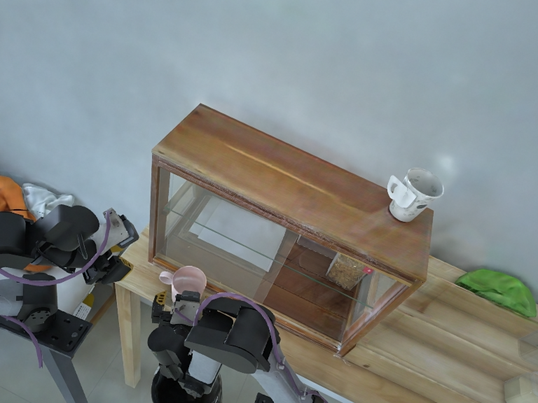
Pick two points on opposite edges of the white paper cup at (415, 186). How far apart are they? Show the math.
Real size ≈ 10.7 cm
Edge pixels: (389, 207), (432, 173)
Apparent size = sqrt((432 - 389)^2 + (207 - 173)^2) = 55 px
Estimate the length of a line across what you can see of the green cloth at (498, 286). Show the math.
Real size ≈ 19.0 cm
Edge pixels: (467, 272), (535, 304)
Apparent size = sqrt((535 - 467)^2 + (304 - 272)^2) = 75 px
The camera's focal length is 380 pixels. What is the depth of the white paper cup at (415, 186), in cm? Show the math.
Distance from the camera = focal length * real size / apparent size = 380 * 10.7 / 55 = 73.9 cm
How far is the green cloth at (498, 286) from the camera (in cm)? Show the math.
Distance from the camera = focal length * real size / apparent size = 380 * 19.0 / 75 = 96.3 cm
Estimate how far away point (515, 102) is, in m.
0.733
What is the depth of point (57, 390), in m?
1.634
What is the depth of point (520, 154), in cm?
79.4
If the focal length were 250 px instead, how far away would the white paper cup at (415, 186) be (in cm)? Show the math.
Distance from the camera = focal length * real size / apparent size = 250 * 10.7 / 55 = 48.6 cm
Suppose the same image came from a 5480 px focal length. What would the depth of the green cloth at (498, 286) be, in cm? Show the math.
Distance from the camera = focal length * real size / apparent size = 5480 * 19.0 / 75 = 1388.3 cm
